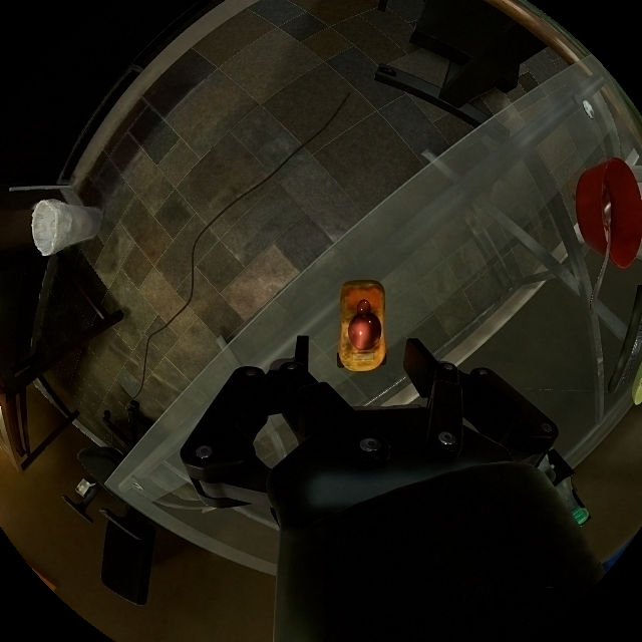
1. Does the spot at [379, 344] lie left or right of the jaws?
Right
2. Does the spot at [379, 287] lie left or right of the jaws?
Right
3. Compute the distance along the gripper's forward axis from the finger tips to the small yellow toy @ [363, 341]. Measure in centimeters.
2.3 cm
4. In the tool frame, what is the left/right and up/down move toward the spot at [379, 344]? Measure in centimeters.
Right by 2.4 cm, down by 1.5 cm
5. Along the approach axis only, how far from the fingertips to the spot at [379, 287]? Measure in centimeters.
3.3 cm
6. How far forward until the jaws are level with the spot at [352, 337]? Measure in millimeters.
27 mm
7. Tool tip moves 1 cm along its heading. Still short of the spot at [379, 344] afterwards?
Yes
